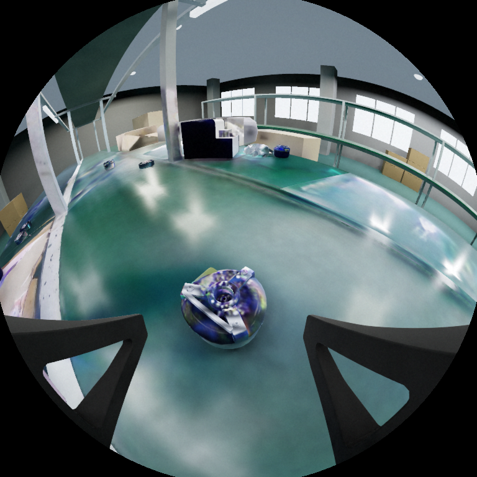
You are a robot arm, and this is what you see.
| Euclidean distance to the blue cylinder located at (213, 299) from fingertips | 1.5 inches |
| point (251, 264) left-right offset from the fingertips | right 0.9 inches |
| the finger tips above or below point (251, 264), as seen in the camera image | below |
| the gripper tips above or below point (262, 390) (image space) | above |
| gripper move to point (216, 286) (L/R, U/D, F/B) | left 0.3 inches / up 0.2 inches / forward 1.9 inches |
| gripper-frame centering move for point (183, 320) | left 1.7 inches / down 1.5 inches |
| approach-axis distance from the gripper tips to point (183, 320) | 2.5 inches |
